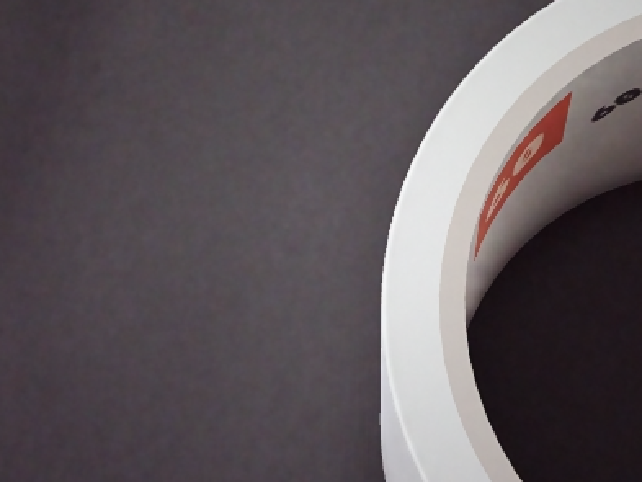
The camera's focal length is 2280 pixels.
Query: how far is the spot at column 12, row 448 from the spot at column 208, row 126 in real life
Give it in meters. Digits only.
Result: 0.06
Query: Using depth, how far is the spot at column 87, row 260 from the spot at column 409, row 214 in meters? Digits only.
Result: 0.08
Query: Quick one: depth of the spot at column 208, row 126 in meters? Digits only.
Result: 0.37
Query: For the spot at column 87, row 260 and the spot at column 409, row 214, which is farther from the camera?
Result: spot at column 87, row 260
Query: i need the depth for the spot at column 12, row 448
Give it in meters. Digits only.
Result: 0.35
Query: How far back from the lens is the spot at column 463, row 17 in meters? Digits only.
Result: 0.38
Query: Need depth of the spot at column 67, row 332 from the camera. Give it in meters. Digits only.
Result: 0.36
